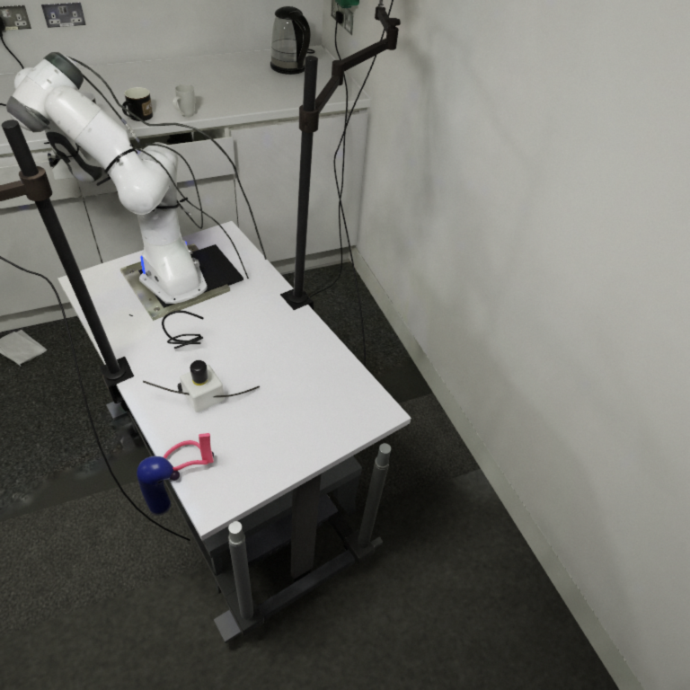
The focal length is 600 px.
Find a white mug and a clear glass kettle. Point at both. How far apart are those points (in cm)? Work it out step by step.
White mug: pixel (188, 103), depth ≈ 226.0 cm
Clear glass kettle: pixel (297, 32), depth ≈ 251.7 cm
Offset in the image plane ≈ 56.0 cm
Depth offset = 251.7 - 226.0 = 25.7 cm
Straight-line distance = √(offset in the image plane² + depth offset²) = √(56.0² + 25.7²) = 61.6 cm
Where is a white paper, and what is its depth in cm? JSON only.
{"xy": [21, 341], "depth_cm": 265.2}
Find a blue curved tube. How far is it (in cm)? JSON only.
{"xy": [148, 473], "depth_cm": 137.6}
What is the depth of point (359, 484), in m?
2.29
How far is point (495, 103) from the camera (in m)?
1.76
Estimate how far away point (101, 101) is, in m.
2.35
